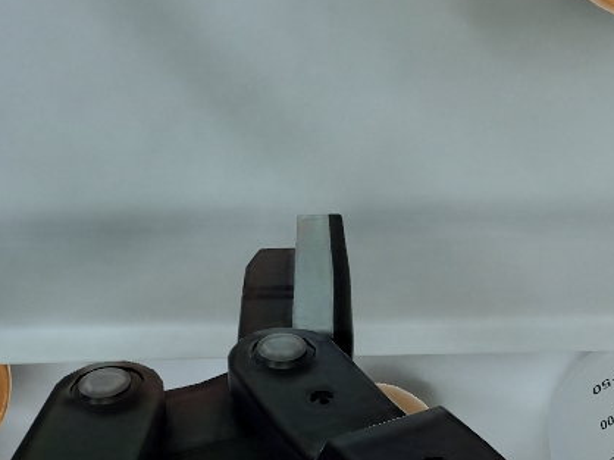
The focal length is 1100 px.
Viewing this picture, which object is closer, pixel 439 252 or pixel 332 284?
pixel 332 284

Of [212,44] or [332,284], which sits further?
[212,44]

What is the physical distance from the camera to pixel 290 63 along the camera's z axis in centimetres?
24.9

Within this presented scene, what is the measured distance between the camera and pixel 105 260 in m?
0.27

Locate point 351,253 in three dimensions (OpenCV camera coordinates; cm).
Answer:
(1.1, 0.6, 27.4)

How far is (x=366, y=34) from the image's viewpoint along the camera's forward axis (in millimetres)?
245

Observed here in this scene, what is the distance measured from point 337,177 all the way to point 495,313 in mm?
51

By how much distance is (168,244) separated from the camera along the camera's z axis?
27.4cm

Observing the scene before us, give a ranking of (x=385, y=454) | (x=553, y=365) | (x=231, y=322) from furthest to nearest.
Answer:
(x=553, y=365)
(x=231, y=322)
(x=385, y=454)

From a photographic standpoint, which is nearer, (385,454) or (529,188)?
(385,454)

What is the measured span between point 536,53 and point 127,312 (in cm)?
11.3

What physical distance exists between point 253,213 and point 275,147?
0.02 metres

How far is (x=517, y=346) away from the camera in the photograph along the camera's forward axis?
270 millimetres

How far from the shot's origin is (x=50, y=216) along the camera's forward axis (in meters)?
0.27

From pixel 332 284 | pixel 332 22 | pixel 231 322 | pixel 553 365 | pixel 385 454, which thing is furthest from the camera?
pixel 553 365

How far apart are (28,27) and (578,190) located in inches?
5.38

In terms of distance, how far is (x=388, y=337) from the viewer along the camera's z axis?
267 millimetres

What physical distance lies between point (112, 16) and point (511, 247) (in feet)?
0.37

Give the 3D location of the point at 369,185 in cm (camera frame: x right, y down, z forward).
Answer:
(1.5, -1.1, 27.1)

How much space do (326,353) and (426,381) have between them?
0.686 feet

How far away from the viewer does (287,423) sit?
0.356 feet

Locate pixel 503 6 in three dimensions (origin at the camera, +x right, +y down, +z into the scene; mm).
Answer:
(43, -49, 241)

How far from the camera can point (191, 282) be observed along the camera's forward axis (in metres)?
0.27
